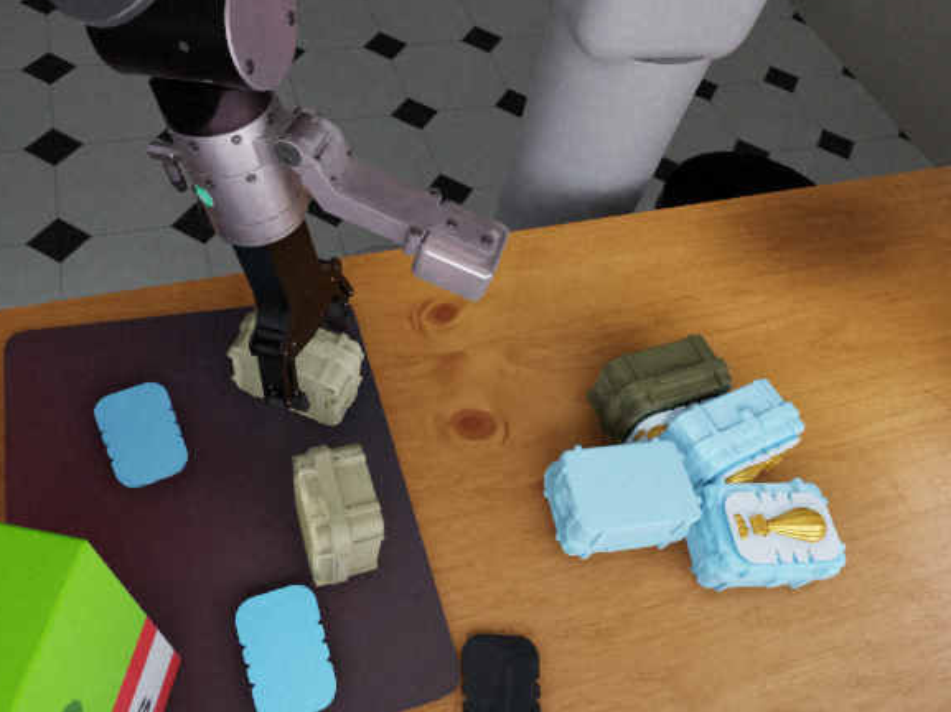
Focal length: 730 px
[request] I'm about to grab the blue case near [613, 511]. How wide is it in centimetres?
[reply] ~10.1 cm
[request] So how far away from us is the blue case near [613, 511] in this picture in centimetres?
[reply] ~50.0 cm
